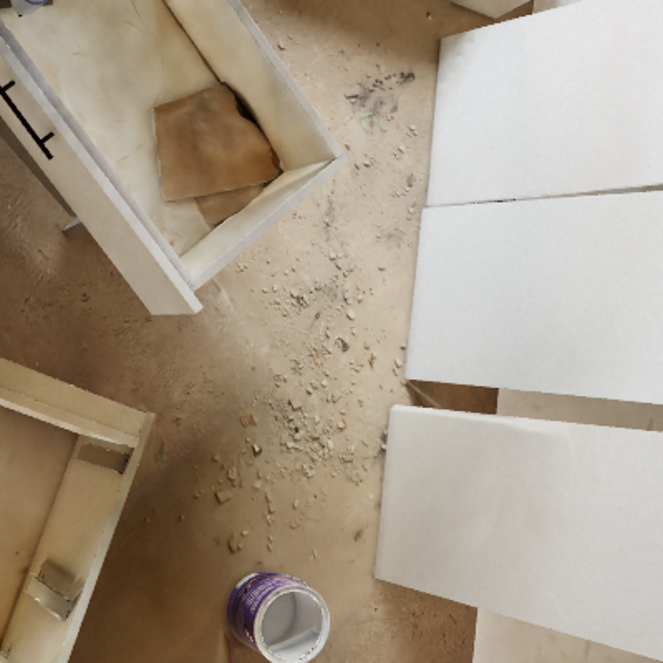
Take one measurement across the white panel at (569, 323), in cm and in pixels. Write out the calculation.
True span ≈ 42.0 cm
Endpoints: (569, 197), (569, 394)
Apparent span = 394 - 197 = 197 px
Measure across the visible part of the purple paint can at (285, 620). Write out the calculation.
True span ≈ 23.7 cm
Endpoints: (235, 588), (322, 644)
Apparent span = sqrt((322 - 235)^2 + (644 - 588)^2) = 103 px
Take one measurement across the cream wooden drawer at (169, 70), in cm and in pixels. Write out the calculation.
True span ≈ 43.1 cm
Endpoints: (41, 168), (247, 11)
Apparent span = sqrt((247 - 41)^2 + (168 - 11)^2) = 259 px
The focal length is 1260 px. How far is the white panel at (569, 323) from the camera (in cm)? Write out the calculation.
Depth = focal length * true span / apparent span = 1260 * 42.0 / 197 = 268.6 cm
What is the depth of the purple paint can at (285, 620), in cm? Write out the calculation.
Depth = focal length * true span / apparent span = 1260 * 23.7 / 103 = 289.9 cm
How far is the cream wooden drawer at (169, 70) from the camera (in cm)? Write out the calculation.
Depth = focal length * true span / apparent span = 1260 * 43.1 / 259 = 209.7 cm
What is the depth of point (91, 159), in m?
1.97
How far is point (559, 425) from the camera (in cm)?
257.1
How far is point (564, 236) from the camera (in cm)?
267.7
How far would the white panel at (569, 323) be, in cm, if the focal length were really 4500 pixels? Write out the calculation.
Depth = focal length * true span / apparent span = 4500 * 42.0 / 197 = 959.4 cm
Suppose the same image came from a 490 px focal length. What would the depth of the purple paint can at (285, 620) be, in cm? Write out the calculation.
Depth = focal length * true span / apparent span = 490 * 23.7 / 103 = 112.7 cm
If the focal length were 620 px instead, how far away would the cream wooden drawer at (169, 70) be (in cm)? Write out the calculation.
Depth = focal length * true span / apparent span = 620 * 43.1 / 259 = 103.2 cm
